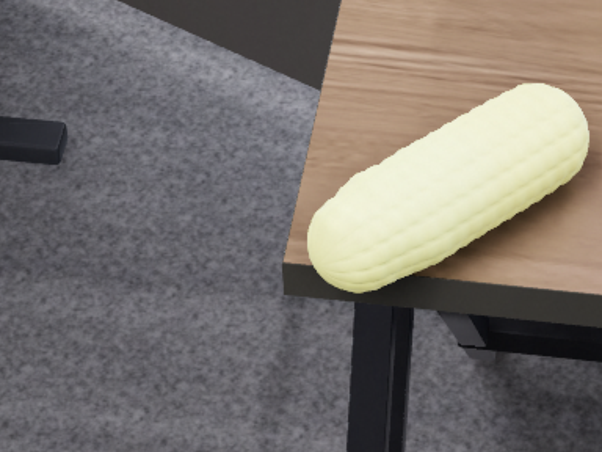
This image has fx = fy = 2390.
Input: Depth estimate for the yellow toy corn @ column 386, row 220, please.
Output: Depth: 68 cm.
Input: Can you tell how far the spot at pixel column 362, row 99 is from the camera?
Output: The spot at pixel column 362, row 99 sits about 75 cm away.
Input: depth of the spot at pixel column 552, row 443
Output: I'd estimate 155 cm.
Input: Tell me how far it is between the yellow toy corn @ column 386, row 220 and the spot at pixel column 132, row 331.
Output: Around 96 cm, point to point.
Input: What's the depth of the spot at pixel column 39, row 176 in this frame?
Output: Roughly 172 cm.
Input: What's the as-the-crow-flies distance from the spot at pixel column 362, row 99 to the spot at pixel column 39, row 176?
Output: About 99 cm apart.
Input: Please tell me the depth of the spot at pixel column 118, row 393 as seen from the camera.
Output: Around 159 cm.
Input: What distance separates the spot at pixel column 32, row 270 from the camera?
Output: The camera is 166 cm from the spot at pixel column 32, row 270.
